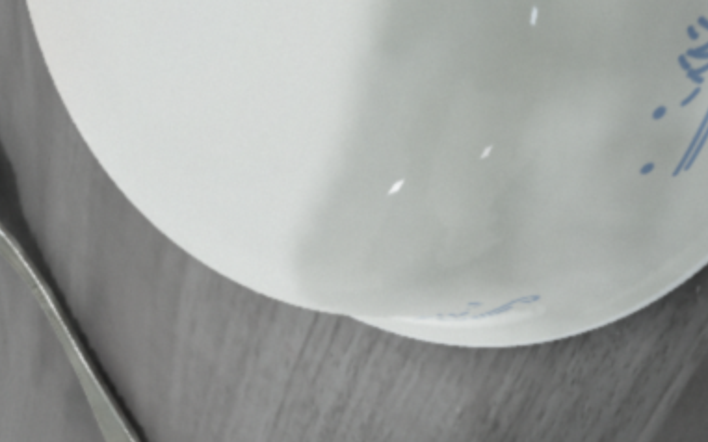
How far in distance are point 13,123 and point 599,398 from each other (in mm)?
165

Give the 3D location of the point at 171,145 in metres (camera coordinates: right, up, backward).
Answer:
(-0.029, 0.012, -0.179)

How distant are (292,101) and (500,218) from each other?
3.4 centimetres

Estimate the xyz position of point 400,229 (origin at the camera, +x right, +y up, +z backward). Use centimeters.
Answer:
(0.7, -0.1, -16.0)

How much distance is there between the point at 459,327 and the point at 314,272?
0.046 meters

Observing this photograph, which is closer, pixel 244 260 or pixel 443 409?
pixel 244 260

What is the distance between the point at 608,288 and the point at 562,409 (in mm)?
33

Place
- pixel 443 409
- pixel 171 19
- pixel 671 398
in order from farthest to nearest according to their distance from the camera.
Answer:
pixel 443 409, pixel 671 398, pixel 171 19

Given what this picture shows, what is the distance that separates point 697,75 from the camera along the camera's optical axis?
0.152m

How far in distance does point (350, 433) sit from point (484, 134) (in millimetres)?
115

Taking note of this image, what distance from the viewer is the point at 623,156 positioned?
0.155 meters

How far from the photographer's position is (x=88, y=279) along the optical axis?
28.8cm

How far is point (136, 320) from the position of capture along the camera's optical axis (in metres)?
0.281

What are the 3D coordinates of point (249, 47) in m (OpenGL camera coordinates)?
(-0.015, 0.025, -0.163)

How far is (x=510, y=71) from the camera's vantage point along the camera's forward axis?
0.469ft

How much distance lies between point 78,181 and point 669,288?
0.500 ft

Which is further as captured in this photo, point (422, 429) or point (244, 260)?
point (422, 429)

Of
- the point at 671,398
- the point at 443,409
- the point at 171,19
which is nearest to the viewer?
the point at 171,19

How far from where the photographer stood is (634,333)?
0.641 feet

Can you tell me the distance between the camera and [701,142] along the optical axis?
0.161m

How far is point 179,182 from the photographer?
18.0 cm

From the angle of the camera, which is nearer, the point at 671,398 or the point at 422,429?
the point at 671,398

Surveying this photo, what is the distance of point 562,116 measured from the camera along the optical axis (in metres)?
0.146
